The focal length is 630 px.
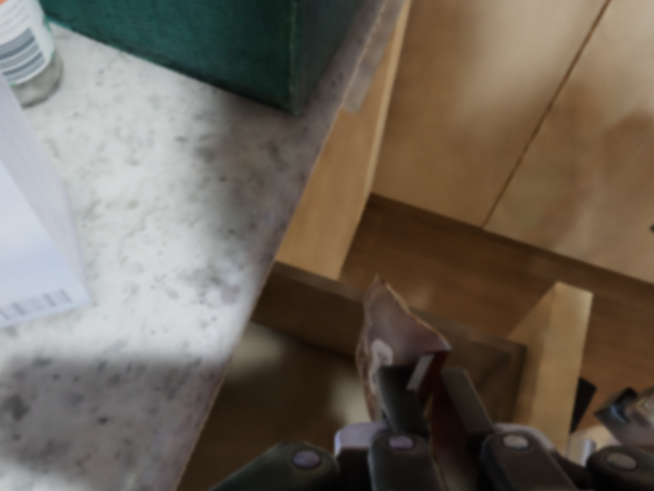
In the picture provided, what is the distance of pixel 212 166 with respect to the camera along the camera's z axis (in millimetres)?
283

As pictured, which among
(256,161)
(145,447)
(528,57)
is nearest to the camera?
(145,447)

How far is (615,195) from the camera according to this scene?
96.7cm

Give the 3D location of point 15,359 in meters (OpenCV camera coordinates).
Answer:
(-0.117, 0.043, 0.236)

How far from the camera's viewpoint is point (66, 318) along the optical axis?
24.5cm

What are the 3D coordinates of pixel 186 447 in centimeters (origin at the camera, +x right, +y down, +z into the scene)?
(-5.3, 7.6, 23.4)

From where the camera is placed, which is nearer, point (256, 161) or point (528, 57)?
point (256, 161)

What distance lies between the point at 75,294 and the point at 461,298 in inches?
41.40

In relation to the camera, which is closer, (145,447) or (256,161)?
(145,447)

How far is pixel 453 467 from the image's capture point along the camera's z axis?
0.462ft

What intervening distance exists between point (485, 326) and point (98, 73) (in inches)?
39.83

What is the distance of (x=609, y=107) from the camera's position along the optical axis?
0.835m

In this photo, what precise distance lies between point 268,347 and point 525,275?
0.971 m

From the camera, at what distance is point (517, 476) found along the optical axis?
0.357 feet

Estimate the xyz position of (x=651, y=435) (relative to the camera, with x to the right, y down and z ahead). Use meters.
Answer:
(0.156, 0.092, 0.302)

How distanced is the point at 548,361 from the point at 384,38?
0.252 meters

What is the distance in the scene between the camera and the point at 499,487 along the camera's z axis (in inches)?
4.36

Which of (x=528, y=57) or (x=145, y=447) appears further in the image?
(x=528, y=57)

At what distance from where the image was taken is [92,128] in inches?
11.37

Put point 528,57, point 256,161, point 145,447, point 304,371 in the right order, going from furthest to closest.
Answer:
point 528,57 → point 304,371 → point 256,161 → point 145,447

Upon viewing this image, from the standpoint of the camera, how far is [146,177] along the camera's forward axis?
0.278m

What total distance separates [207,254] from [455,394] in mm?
143

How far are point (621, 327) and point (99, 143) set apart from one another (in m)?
1.160
